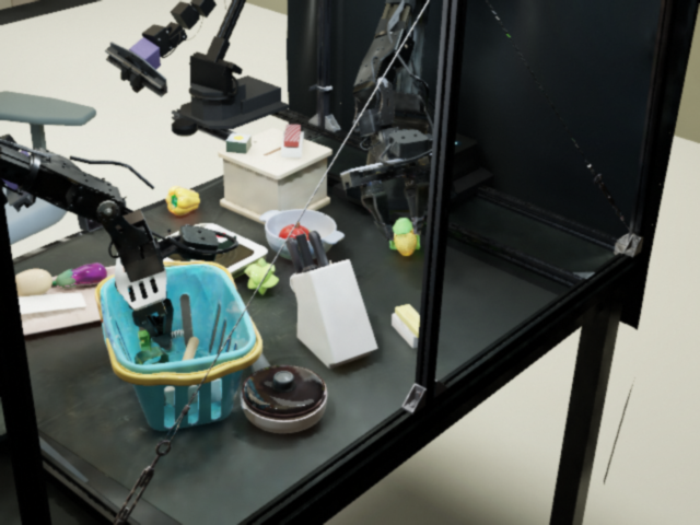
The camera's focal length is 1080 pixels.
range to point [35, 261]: 1.80 meters
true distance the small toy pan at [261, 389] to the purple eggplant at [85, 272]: 0.44 meters
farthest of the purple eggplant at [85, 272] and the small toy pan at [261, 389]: The purple eggplant
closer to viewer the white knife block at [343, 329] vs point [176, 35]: The white knife block at [343, 329]
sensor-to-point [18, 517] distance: 1.29 meters
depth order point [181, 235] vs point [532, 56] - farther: Point [532, 56]
